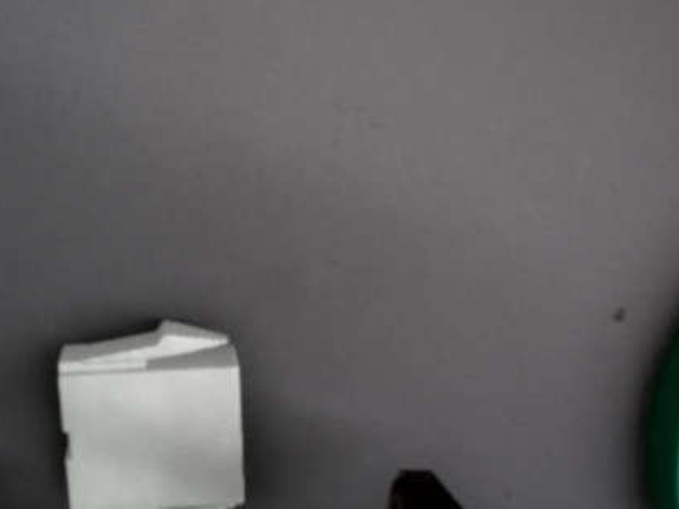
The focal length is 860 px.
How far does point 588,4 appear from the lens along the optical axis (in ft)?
0.431

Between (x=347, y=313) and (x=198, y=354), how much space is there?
24 mm

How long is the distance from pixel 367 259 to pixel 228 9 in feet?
0.139

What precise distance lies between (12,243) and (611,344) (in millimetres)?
93

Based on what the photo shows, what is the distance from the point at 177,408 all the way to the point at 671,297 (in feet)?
0.253

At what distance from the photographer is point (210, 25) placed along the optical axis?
121 mm

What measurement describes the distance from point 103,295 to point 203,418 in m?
0.024

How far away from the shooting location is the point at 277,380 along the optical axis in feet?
0.446

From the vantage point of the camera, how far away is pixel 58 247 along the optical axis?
0.406 feet

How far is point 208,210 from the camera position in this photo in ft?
0.417

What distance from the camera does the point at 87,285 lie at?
12.6cm

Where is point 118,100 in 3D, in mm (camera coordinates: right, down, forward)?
(-32, -22, 120)

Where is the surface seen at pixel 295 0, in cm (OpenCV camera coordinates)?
(-0.7, -3.6, 12.2)

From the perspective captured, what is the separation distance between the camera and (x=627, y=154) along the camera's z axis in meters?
0.138

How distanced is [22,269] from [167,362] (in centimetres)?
2.6

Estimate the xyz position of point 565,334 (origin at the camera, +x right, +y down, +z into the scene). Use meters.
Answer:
(0.033, 0.012, 0.143)

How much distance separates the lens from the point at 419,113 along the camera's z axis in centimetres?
13.0

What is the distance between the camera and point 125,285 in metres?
0.127
